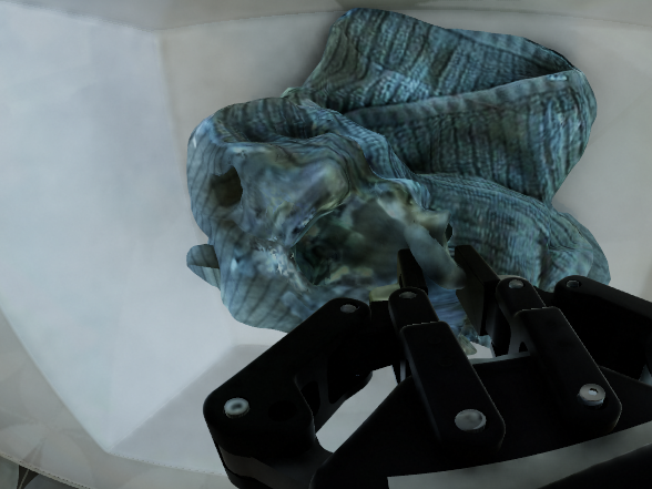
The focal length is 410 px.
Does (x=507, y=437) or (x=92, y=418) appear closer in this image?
(x=507, y=437)

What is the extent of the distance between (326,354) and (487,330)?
61mm

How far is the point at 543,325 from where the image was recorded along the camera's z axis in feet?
0.292

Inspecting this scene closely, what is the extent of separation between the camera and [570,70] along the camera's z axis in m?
0.178

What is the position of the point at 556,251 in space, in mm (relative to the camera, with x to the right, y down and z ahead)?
(126, 8, 201)

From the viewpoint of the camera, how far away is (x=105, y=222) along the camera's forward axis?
228 millimetres

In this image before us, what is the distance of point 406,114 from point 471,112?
3.6 cm

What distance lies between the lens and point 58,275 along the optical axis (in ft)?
0.694

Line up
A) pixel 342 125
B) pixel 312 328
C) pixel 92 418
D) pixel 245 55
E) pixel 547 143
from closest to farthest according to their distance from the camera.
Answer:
pixel 312 328
pixel 342 125
pixel 547 143
pixel 245 55
pixel 92 418

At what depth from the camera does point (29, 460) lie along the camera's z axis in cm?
33.9

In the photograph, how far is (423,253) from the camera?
0.454ft

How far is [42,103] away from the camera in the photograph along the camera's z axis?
173 mm

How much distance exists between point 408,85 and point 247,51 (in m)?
0.096

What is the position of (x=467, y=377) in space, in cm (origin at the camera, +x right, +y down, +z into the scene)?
(2.8, 2.8, 7.7)

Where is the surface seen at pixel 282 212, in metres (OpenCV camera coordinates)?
(-0.018, -0.013, 0.165)

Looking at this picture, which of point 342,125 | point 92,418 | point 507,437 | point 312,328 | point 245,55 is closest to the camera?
point 507,437

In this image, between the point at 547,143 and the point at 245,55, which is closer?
the point at 547,143

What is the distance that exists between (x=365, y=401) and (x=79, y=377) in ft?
0.684

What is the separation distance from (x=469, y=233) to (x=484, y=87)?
0.084 meters

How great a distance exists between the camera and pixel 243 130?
15.9 cm

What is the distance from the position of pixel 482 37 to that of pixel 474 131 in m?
0.057

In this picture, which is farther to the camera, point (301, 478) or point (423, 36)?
point (423, 36)

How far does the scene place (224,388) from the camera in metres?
0.086
